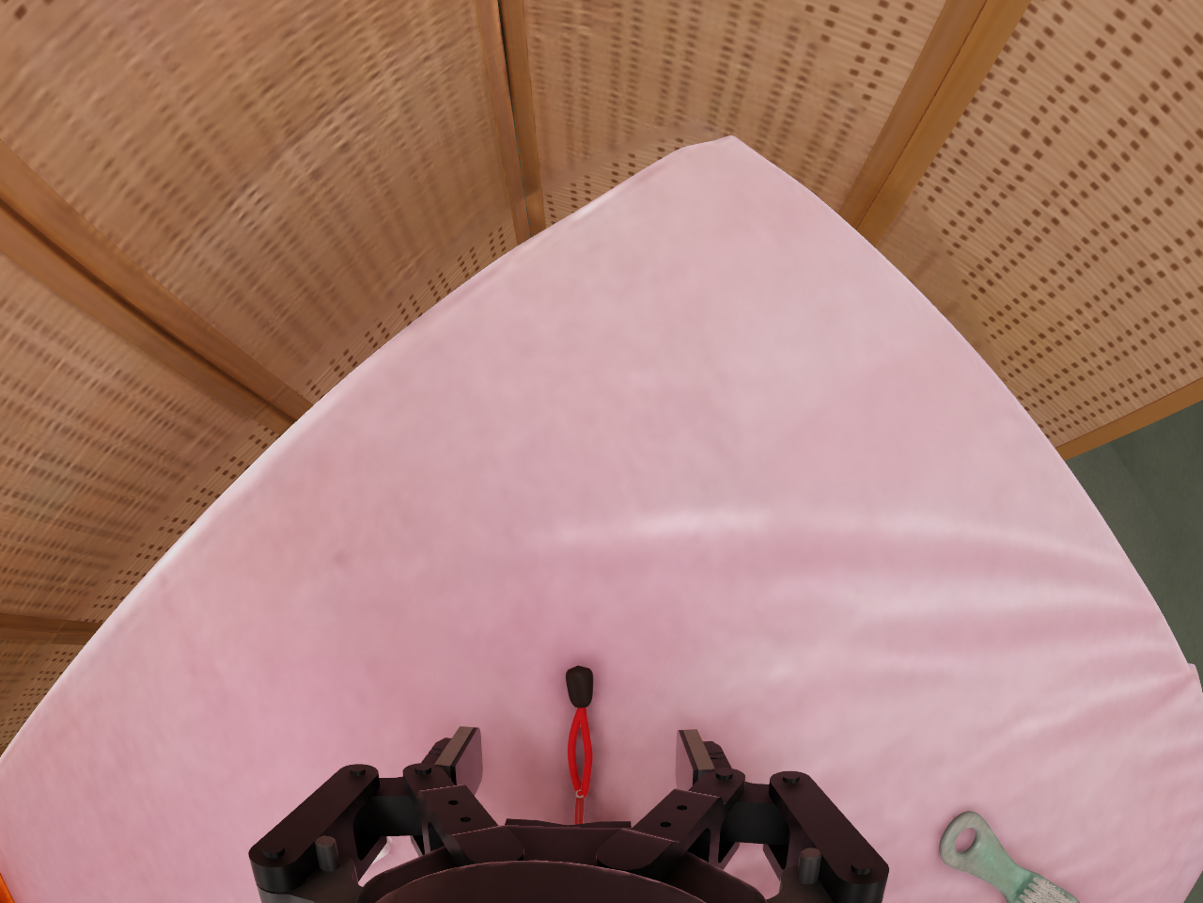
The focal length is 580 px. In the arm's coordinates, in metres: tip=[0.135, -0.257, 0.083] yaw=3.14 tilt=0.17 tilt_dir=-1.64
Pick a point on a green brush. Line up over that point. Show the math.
Green brush: at (991, 854)
Where the gripper would land: (581, 724)
Offset right in the picture: about 0.223 m
Offset up in the picture: about -0.105 m
Picture right, in the arm's axes = (cos(yaw), sin(yaw)) = (cos(3.14), sin(3.14)) = (-1.000, 0.002)
Picture up, in the arm's axes = (-sin(yaw), cos(yaw)) = (-0.002, -1.000)
Move = offset right * picture right + offset up * picture up = 0.223 * (-1.000, 0.002) + (-0.105) * (-0.002, -1.000) = (-0.223, 0.105) m
New position = tip + move = (0.135, -0.257) + (-0.223, 0.105) = (-0.088, -0.152) m
Distance to move = sqrt((-0.223)^2 + 0.105^2) = 0.246 m
Lined up to begin with (within 0.02 m)? 0.246 >= 0.02, so no
